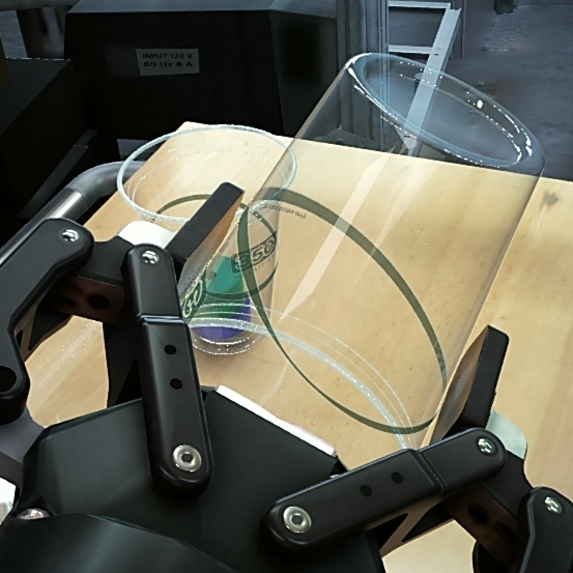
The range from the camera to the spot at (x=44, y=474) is 7.3 in.
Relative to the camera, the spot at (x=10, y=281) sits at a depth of 8.3 in.
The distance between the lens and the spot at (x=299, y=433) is 8.4 in.
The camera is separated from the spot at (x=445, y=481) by 8.4 in.
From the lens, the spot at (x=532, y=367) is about 20.8 in away.
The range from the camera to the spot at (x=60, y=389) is 21.3 in.
